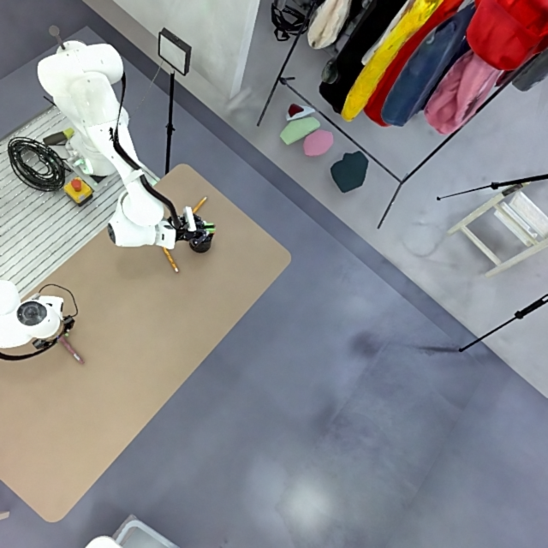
(1) Give the depth of the spot at column 342, row 279 relative to the camera. I need it in m. A rough figure will do.
Solution: 2.8
(2) Give the depth of the emergency stop button at pixel column 75, row 195 relative to the camera. I need it in m. A rough figure will do.
Solution: 1.8
(3) Give the depth of the spot at column 122, row 413 relative to the camera. I need it in m. A rough figure will do.
Solution: 1.5
(4) Give the depth of the spot at column 273, row 153 relative to the camera. I need it in m. A rough figure will do.
Solution: 3.0
(5) Give the depth of the spot at column 426, row 436 relative to the camera. I need it in m. A rough figure will do.
Solution: 2.6
(6) Give the depth of the spot at column 420, row 25 relative to the camera. I need it in m. A rough figure will do.
Solution: 1.7
(7) am i right that the spot at column 176, row 492 is further from camera than the spot at column 110, row 432
Return a boolean.
Solution: True
(8) The spot at column 420, row 25 is how far from the emergency stop button at pixel column 75, row 195? I need it in m. A rough figure will do.
Solution: 1.5
